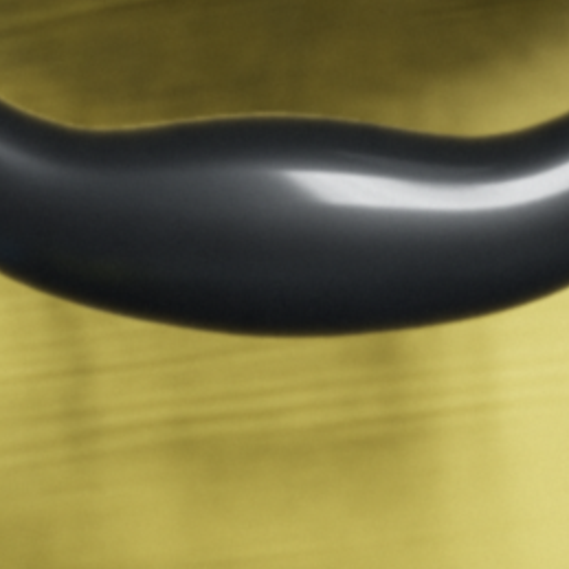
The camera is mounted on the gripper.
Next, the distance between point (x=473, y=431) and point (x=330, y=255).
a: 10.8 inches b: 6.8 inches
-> b
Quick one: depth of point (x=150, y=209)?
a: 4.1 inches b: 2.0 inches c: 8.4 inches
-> a
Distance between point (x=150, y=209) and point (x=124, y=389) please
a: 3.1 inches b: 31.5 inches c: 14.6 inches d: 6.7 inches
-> d
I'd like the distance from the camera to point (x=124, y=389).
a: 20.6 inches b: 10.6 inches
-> b
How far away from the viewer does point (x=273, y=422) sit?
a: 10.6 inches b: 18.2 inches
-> a
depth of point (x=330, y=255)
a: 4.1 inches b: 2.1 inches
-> a
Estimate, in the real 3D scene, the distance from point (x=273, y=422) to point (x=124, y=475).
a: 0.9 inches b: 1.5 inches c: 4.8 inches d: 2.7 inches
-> b
